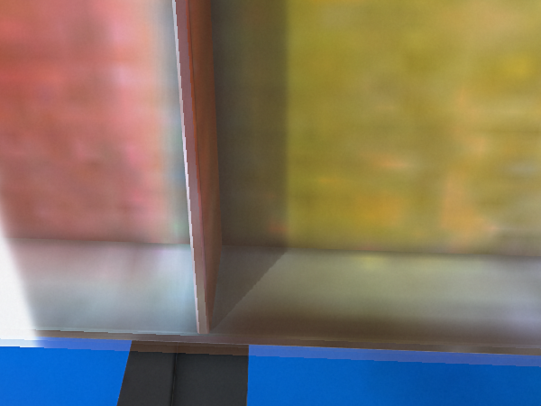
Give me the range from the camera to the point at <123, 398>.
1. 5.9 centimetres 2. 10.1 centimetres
2
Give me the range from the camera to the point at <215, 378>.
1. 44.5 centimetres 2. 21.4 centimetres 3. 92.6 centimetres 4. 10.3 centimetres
4
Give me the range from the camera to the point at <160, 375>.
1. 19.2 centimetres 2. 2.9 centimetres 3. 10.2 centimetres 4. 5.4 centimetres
3
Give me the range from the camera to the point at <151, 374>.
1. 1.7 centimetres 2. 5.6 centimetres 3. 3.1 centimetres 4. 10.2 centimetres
4
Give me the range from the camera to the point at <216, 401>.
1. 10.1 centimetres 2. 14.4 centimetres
1
